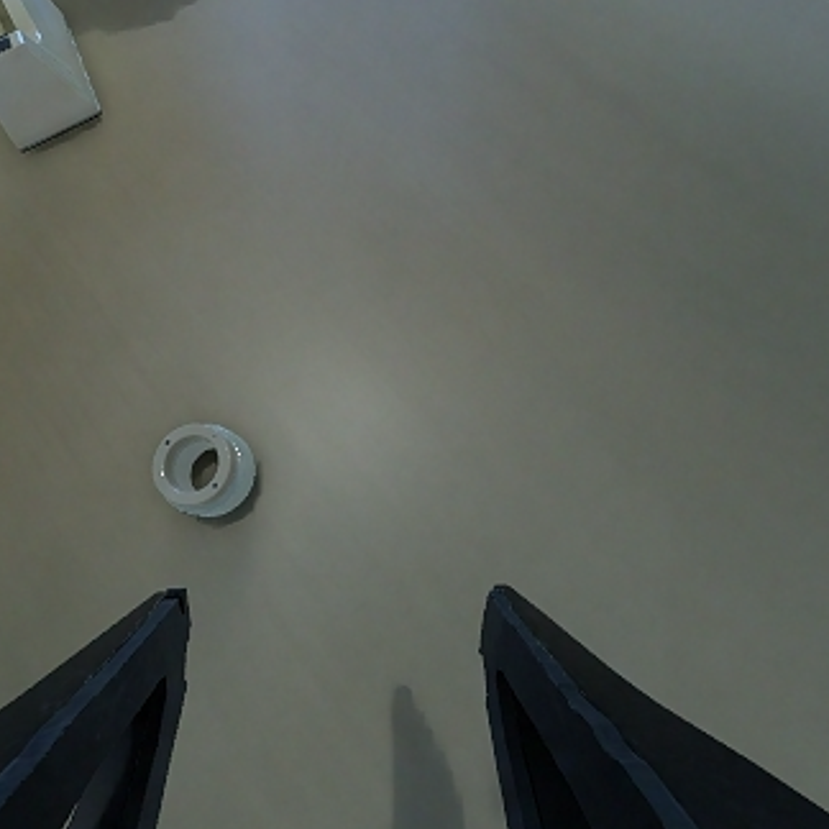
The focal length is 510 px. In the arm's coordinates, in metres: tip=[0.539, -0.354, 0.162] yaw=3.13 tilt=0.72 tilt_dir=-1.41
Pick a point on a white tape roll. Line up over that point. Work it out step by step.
White tape roll: pixel (244, 466)
Spot straight below the gripper: (393, 576)
Error right in the image ≈ -0.069 m
Error up in the image ≈ 0.050 m
Image right, in the arm's axes = (cos(yaw), sin(yaw)) = (cos(3.13), sin(3.13)) = (-1.000, 0.012)
Image up, in the arm's axes = (-sin(yaw), cos(yaw)) = (-0.012, -1.000)
Move = error right × image right + error up × image up = -0.069 × (-1.000, 0.012) + 0.050 × (-0.012, -1.000) = (0.068, -0.051) m
Target = tip + move = (0.539, -0.354) + (0.068, -0.051) = (0.607, -0.405) m
Distance to move = √(0.068² + (-0.051)²) = 0.085 m
Already lined up (within 0.02 m)? 0.085 ≥ 0.02, so no
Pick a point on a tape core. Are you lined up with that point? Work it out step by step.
Tape core: pixel (228, 466)
Spot straight below the gripper: (393, 576)
Error right in the image ≈ -0.072 m
Error up in the image ≈ 0.049 m
Image right, in the arm's axes = (cos(yaw), sin(yaw)) = (cos(3.13), sin(3.13)) = (-1.000, 0.012)
Image up, in the arm's axes = (-sin(yaw), cos(yaw)) = (-0.012, -1.000)
Move = error right × image right + error up × image up = -0.072 × (-1.000, 0.012) + 0.049 × (-0.012, -1.000) = (0.071, -0.050) m
Target = tip + move = (0.539, -0.354) + (0.071, -0.050) = (0.610, -0.404) m
Distance to move = √(0.071² + (-0.050)²) = 0.087 m
Lined up (within 0.02 m)? 0.087 ≥ 0.02, so no
